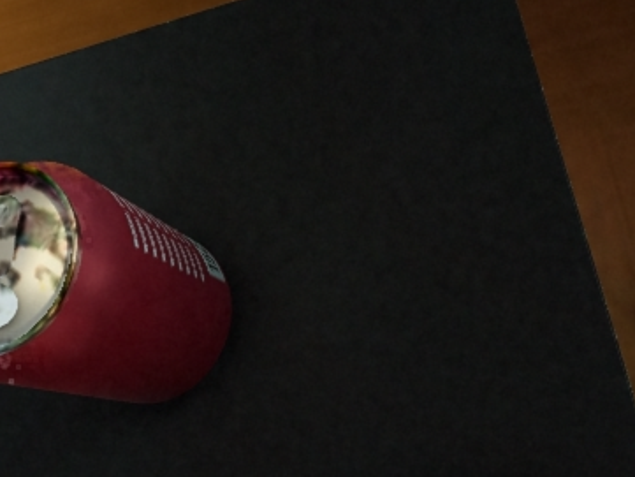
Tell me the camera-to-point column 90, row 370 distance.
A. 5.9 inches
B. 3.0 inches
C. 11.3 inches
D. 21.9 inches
C. 11.3 inches
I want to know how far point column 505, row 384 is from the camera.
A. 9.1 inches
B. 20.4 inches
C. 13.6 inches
C. 13.6 inches
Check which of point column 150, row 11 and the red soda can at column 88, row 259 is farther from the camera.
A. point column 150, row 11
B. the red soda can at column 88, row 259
A. point column 150, row 11
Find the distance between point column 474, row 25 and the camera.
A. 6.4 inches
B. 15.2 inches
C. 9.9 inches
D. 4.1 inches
B. 15.2 inches
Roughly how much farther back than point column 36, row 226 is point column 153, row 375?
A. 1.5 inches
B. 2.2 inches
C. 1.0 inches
B. 2.2 inches
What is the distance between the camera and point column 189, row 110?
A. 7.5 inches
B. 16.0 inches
B. 16.0 inches
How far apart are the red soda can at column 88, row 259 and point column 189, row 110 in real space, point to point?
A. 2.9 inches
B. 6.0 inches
B. 6.0 inches
